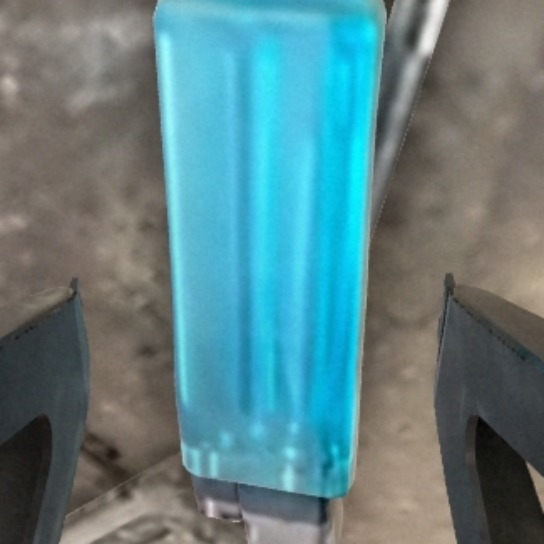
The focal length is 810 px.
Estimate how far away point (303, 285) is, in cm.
9.3
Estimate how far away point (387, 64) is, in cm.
9.3
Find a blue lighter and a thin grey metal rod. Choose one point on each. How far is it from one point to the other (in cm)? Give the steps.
Blue lighter: pixel (288, 449), depth: about 10.5 cm
Thin grey metal rod: pixel (422, 5), depth: about 8.8 cm
Offset in the image plane: about 5.5 cm
Depth offset = 10.5 - 8.8 = 1.7 cm
Straight-line distance = sqrt(offset in the image plane^2 + depth offset^2) = sqrt(5.5^2 + 1.7^2) = 5.8 cm
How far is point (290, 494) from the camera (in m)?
0.11
